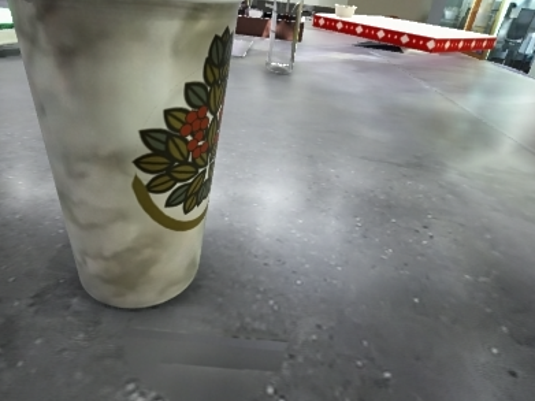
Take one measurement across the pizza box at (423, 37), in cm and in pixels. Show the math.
Real size ≈ 64.0 cm
Endpoints: (313, 19), (489, 49)
Size in the image = √((489 − 313)² + (49 − 19)²) = 179 px
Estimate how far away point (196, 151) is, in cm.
15.2
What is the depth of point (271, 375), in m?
0.161
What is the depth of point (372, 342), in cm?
18.1
